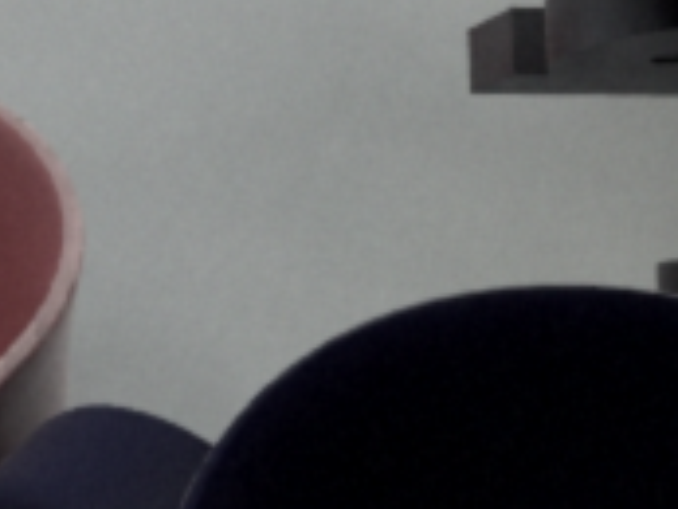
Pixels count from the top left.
How far back from the lens is the spot at pixel (119, 256)? I need it in m. Digits only.
0.288
How far off is the spot at pixel (193, 334) from whoever took this picture? I need it in m. Digits only.
0.271
Find which of the spot at pixel (201, 150) and the spot at pixel (103, 428) lies farther from the camera.
spot at pixel (201, 150)
The spot at pixel (676, 142) is less than 0.81 meters from camera, true?
Yes.
Distance of the spot at pixel (107, 366) from the lens? I need it in m. Digits only.
0.260
Tell me how far into the scene the spot at pixel (625, 373) sits, measured from the camera. I need it in m. Digits only.
0.122
